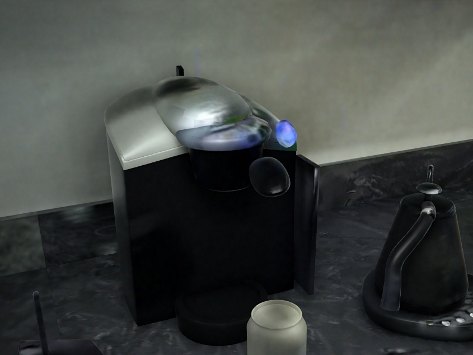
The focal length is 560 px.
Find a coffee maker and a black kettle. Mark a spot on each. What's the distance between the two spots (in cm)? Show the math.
Coffee maker: at (176, 178), depth ≈ 75.9 cm
Black kettle: at (421, 269), depth ≈ 76.1 cm
Offset across the image ≈ 35.4 cm
Depth offset = 76.1 - 75.9 = 0.2 cm
Straight-line distance = √(offset across the image² + depth offset²) = √(35.4² + 0.2²) = 35.4 cm
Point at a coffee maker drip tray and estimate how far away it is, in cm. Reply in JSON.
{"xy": [209, 325], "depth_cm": 74.9}
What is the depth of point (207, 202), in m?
0.790
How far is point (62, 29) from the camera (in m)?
0.873
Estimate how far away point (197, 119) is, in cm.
71.6
